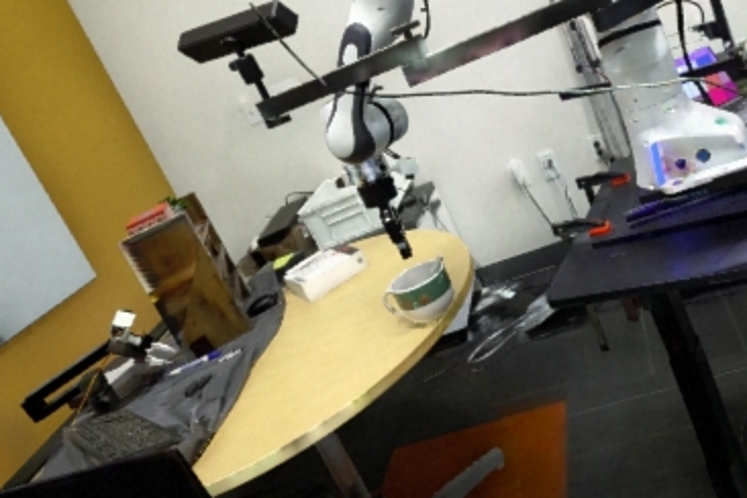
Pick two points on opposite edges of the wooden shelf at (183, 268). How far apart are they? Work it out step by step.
Real size ~ 35.0 cm
Edge pixels: (158, 222), (226, 344)
Size in the image = sqrt((226 - 158)**2 + (344 - 222)**2) = 140 px
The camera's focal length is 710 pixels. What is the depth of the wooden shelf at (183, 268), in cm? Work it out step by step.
Distance = focal length * real size / size in the image = 710 * 35.0 / 140 = 177.5 cm
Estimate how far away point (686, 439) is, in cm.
186.3
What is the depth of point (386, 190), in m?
1.427
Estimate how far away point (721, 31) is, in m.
2.639
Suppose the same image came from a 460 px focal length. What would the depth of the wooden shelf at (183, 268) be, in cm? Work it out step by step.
Distance = focal length * real size / size in the image = 460 * 35.0 / 140 = 115.0 cm
